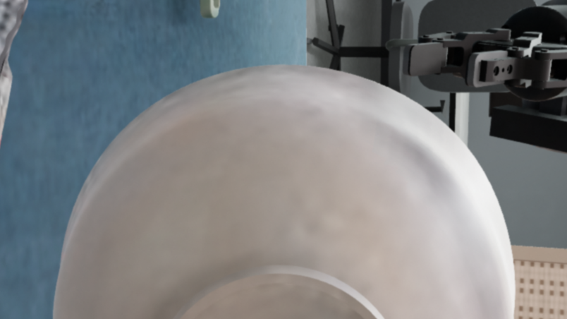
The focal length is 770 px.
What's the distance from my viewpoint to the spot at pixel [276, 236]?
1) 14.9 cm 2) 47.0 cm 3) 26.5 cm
1

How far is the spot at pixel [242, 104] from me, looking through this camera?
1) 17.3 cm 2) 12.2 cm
1

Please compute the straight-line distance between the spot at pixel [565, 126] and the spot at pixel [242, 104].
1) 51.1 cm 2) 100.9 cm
1

